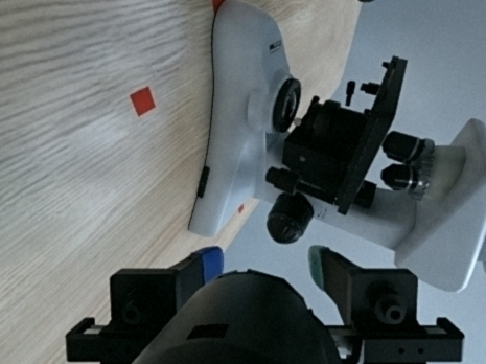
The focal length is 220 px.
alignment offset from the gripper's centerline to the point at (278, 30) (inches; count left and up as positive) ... (-0.5, 8.5)
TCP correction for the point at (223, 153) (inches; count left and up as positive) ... (2.2, 3.4)
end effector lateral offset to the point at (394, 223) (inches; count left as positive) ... -6.0
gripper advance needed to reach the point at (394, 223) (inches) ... 3.2
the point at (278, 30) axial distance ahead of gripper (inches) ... 2.6
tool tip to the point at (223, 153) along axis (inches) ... 4.1
